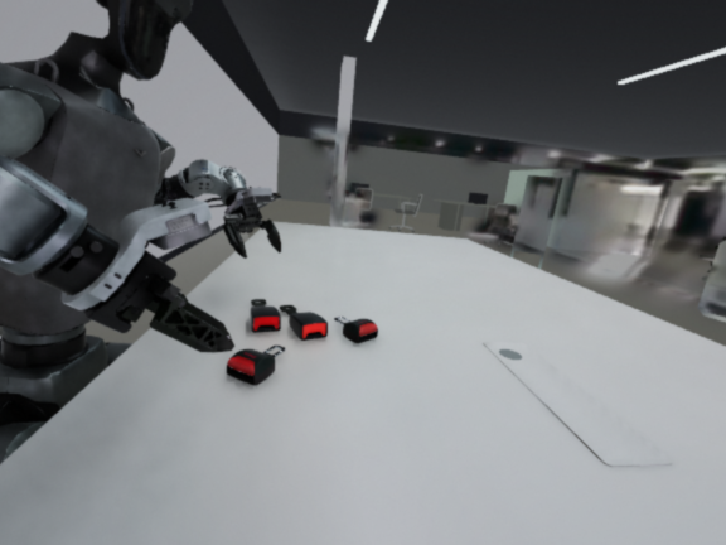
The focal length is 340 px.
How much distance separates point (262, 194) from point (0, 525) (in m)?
0.53

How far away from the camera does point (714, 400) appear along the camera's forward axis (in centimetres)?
53.6

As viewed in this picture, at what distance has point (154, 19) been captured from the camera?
40.8cm

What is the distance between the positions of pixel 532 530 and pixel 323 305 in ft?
1.78

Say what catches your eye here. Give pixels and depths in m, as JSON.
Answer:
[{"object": "black seat belt extender", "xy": [240, 369], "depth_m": 0.452}, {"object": "white rectangular panel", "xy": [547, 379], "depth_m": 0.545}, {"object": "black seat belt buckle", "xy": [309, 323], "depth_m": 0.584}]

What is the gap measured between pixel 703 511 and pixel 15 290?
29.36 inches

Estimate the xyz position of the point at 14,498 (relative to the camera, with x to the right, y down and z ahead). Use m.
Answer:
(-0.281, 0.183, 0.277)

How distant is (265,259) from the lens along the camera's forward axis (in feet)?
3.66

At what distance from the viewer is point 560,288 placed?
1142mm

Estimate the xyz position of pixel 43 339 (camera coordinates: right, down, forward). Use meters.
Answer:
(-0.423, 0.089, 0.454)

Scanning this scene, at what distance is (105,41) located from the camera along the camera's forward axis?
38.5 centimetres

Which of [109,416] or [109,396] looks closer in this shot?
[109,416]

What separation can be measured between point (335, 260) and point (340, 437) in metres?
0.85

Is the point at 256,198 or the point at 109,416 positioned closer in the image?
the point at 109,416

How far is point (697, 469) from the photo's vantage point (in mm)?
385

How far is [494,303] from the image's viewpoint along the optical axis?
0.91 m

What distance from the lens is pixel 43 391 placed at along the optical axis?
1.456ft

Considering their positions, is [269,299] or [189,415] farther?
[269,299]
